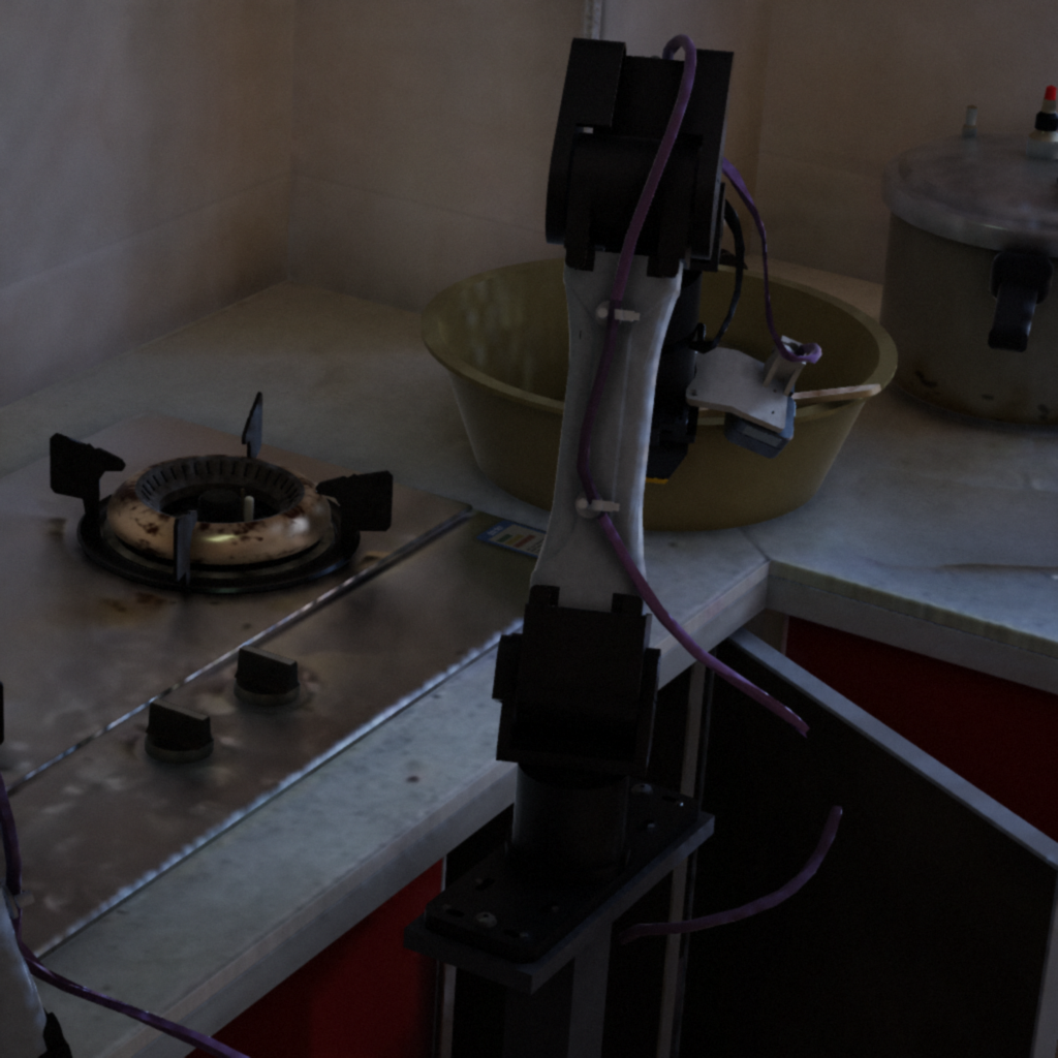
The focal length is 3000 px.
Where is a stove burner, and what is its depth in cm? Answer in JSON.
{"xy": [159, 488], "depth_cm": 206.0}
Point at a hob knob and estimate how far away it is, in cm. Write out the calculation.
Position in the image: (167, 722)
Edge pixels: (146, 728), (213, 738)
Size in pixels = sqrt((213 - 146)^2 + (738 - 728)^2) = 68 px
Actual size ≈ 4.1 cm
Depth = focal length * actual size / size in pixels = 3000 * 4.1 / 68 = 180.9 cm
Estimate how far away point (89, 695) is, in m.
1.828
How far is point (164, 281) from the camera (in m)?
2.407
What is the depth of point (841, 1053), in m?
2.047
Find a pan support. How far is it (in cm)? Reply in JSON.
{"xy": [362, 511], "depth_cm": 202.9}
